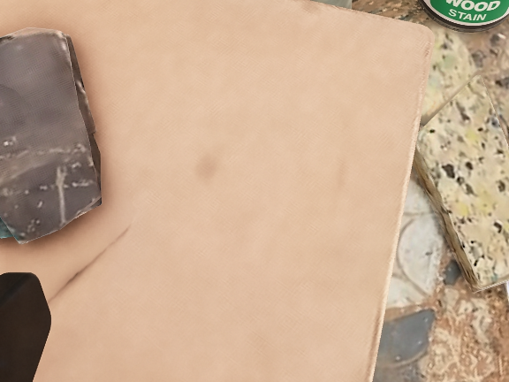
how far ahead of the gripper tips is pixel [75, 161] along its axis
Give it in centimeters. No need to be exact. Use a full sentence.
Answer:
For the fingertips to be even with pixel [75, 161], the arm must advance 18 cm.
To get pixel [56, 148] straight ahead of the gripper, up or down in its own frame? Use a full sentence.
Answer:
In the gripper's frame, pointing straight at pixel [56, 148] requires the gripper to move down.
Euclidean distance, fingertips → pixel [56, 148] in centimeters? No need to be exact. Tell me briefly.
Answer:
Straight-line range from the fingertips to pixel [56, 148]: 24 cm.
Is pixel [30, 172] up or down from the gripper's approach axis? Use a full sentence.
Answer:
In the gripper frame, pointing straight at pixel [30, 172] requires the gripper to move down.
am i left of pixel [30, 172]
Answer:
No.
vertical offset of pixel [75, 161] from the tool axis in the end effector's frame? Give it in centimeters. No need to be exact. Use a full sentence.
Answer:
The TCP, moving up or down in the gripper's frame to center on pixel [75, 161], needs to go 7 cm down.
